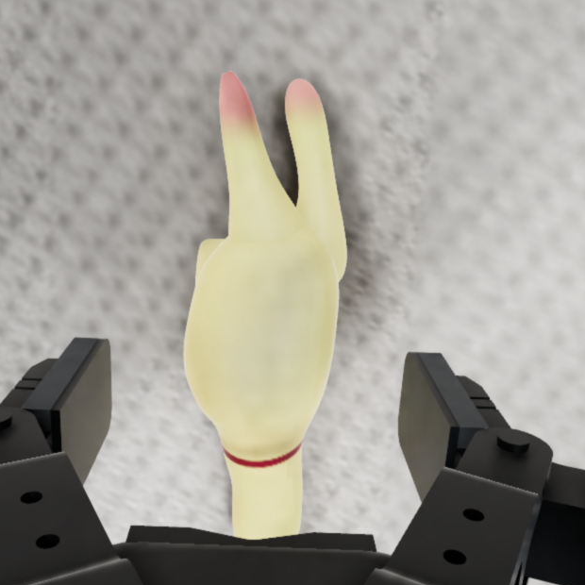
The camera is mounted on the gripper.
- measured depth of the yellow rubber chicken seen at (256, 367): 0.172 m
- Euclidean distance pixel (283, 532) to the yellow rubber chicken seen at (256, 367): 0.062 m
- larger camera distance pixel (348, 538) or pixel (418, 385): pixel (418, 385)
